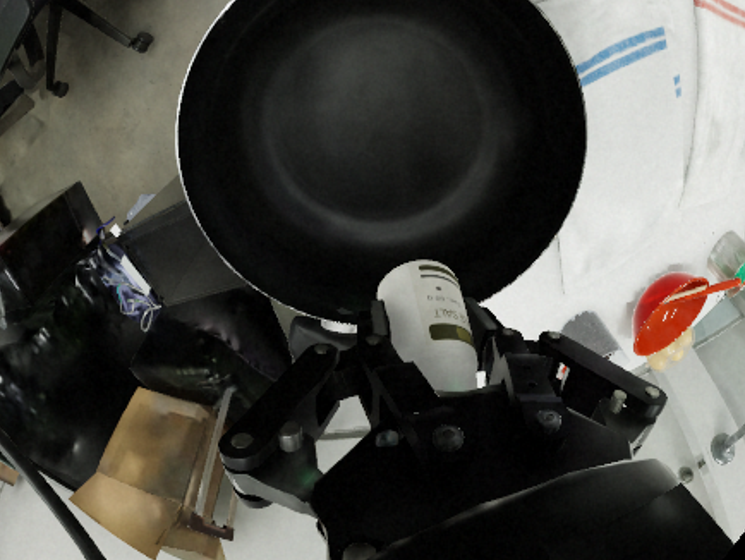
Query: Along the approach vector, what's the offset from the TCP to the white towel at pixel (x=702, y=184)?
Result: Approximately 4.7 inches
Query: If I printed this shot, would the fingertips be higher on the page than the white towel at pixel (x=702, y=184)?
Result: No
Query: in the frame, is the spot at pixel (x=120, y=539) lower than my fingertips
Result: Yes
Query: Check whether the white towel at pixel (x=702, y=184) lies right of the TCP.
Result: Yes
